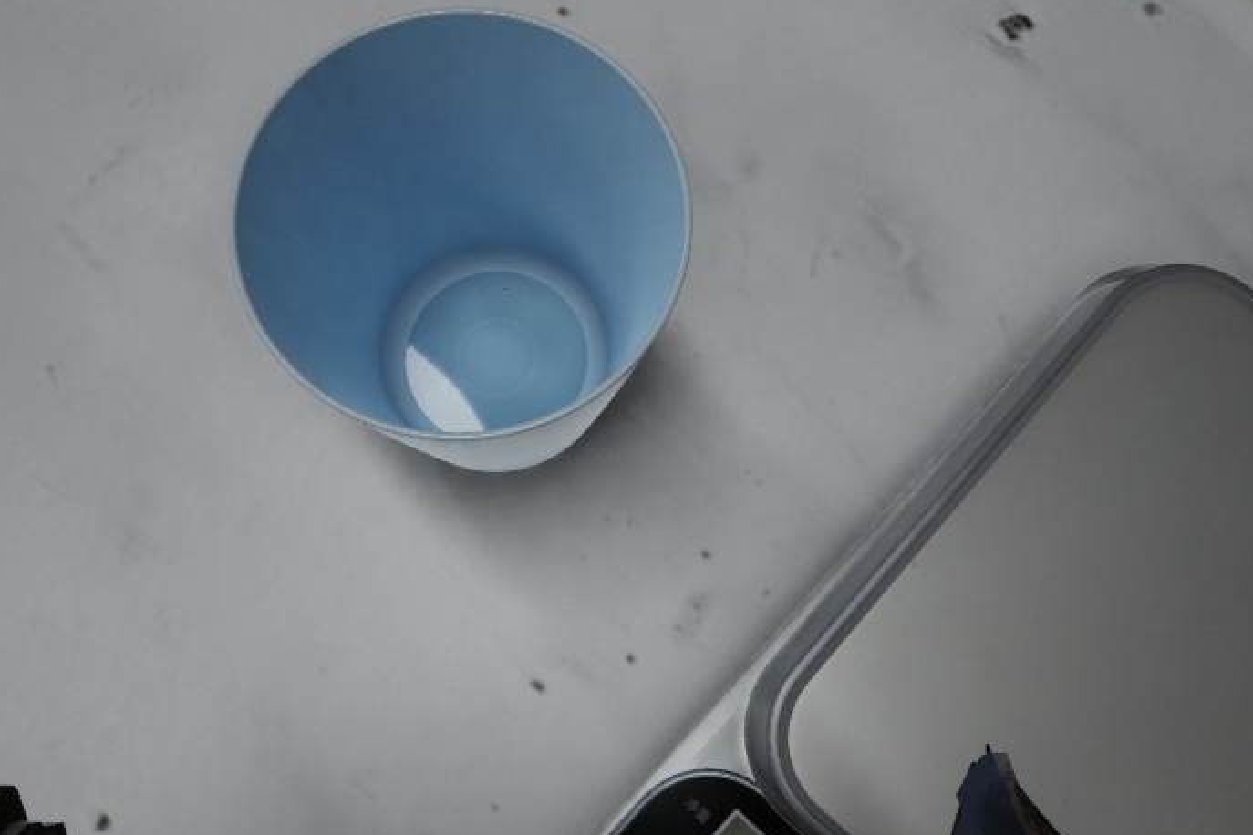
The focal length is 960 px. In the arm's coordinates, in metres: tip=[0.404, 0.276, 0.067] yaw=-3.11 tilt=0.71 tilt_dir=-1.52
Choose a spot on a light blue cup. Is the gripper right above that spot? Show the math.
Light blue cup: pixel (440, 279)
Going straight down, the gripper lands at: (536, 739)
Gap right in the picture ~ -0.024 m
Gap up in the picture ~ 0.111 m
Picture right, in the arm's axes = (cos(yaw), sin(yaw)) = (cos(-3.11), sin(-3.11)) = (-1.000, -0.032)
Picture up, in the arm's axes = (-sin(yaw), cos(yaw)) = (0.032, -1.000)
Move = gap right * picture right + gap up * picture up = -0.024 * (-1.000, -0.032) + 0.111 * (0.032, -1.000) = (0.028, -0.110) m
New position = tip + move = (0.404, 0.276) + (0.028, -0.110) = (0.432, 0.166) m
Length of the move = sqrt(0.028**2 + (-0.110)**2) = 0.114 m
Lined up (within 0.02 m)? 0.114 >= 0.02, so no
